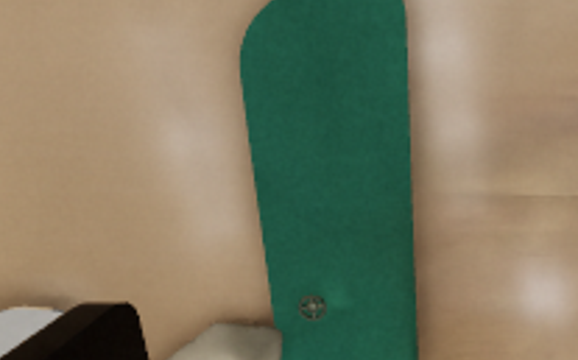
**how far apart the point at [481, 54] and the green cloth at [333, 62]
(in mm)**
58

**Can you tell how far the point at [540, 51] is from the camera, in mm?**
150

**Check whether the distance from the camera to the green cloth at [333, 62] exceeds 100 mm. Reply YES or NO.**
YES

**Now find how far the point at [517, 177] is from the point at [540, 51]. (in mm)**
53

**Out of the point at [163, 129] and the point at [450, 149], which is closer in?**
point at [450, 149]

